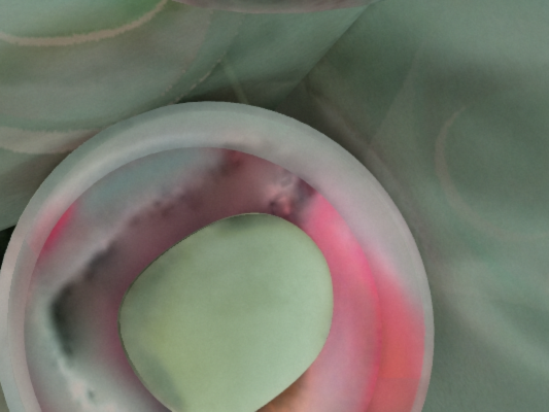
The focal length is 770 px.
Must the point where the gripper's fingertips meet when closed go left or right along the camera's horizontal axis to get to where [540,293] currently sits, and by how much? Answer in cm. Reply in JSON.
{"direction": "right", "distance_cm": 6.2}

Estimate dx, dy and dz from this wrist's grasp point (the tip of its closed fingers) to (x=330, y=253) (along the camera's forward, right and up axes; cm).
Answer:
(14.3, 1.3, -0.2)

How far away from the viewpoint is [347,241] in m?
0.234

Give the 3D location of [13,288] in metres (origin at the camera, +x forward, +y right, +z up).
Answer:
(0.183, -0.062, -0.020)

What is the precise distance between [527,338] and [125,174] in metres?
0.119

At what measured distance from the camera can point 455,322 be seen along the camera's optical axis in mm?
231

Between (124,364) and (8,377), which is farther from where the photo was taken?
(124,364)

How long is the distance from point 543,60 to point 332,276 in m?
0.095

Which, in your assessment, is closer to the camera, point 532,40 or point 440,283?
point 532,40

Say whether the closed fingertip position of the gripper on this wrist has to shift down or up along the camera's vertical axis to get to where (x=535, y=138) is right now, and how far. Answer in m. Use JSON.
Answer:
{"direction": "up", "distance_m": 0.028}

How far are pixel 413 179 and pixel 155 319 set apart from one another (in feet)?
0.271

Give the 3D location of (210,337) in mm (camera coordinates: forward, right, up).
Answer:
(205, -17, -35)

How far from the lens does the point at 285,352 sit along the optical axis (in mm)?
211

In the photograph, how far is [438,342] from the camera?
0.244 meters

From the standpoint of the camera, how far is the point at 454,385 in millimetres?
246

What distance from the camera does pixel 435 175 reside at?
21.1 cm

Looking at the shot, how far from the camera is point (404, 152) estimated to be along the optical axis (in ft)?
0.718

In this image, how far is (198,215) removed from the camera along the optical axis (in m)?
0.222

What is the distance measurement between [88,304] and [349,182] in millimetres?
81

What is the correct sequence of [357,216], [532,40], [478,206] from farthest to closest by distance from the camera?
[357,216], [478,206], [532,40]

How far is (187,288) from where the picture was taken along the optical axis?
20.6 cm

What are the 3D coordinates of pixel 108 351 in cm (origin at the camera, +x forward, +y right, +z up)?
(20.5, -4.4, -3.9)

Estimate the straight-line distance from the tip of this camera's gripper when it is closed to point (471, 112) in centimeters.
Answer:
11.3

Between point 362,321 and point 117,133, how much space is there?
9.1cm

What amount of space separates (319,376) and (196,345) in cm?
4.1

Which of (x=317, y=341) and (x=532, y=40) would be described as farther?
(x=317, y=341)

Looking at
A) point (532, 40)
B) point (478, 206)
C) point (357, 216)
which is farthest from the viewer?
point (357, 216)
